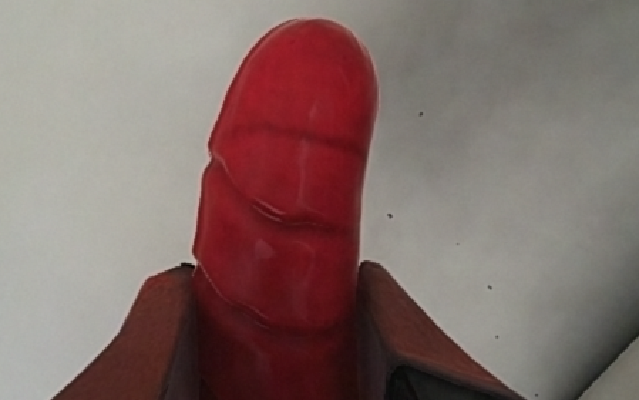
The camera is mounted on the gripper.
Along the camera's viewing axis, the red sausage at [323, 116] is 10 cm out.
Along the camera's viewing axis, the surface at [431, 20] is 20 cm out.
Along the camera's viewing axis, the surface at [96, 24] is 19 cm out.
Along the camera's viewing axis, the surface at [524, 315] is 21 cm out.
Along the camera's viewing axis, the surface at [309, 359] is 10 cm out.
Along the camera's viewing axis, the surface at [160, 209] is 20 cm out.
